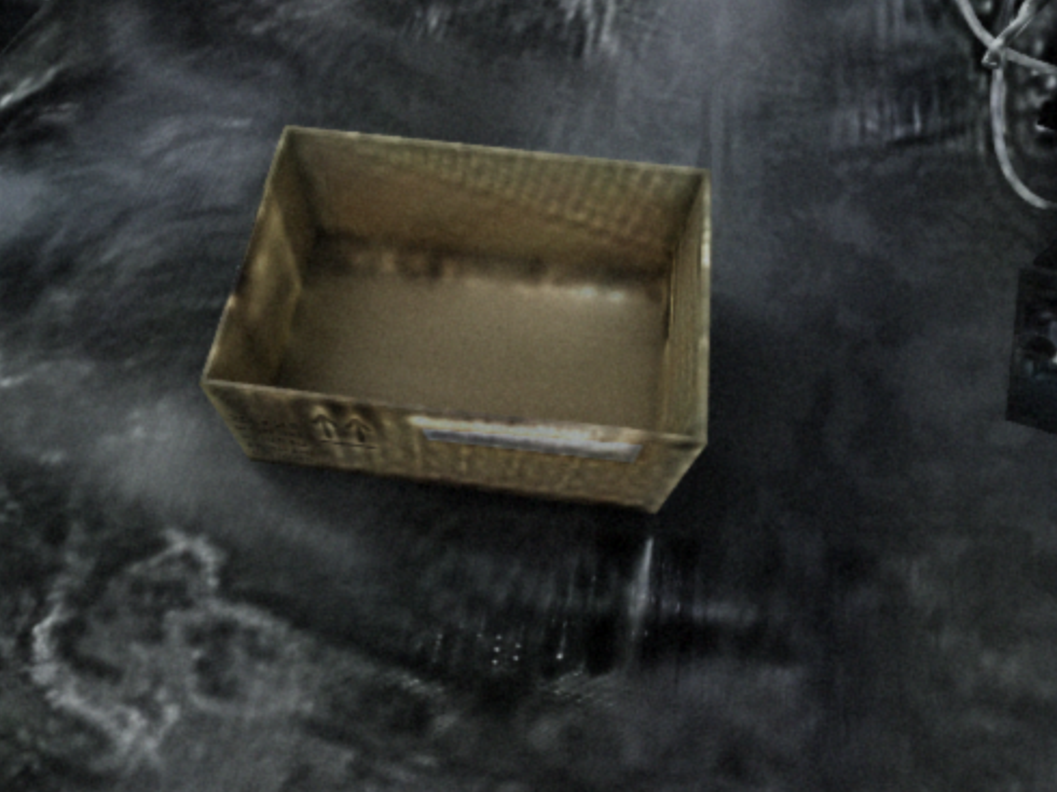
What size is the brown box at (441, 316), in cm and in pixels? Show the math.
True size ~ 23.4 cm
Edge pixels: (228, 294), (709, 344)
Apparent size = sqrt((709 - 228)**2 + (344 - 294)**2) = 484 px
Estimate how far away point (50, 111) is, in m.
0.503
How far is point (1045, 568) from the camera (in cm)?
37.7
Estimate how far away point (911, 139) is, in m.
0.491
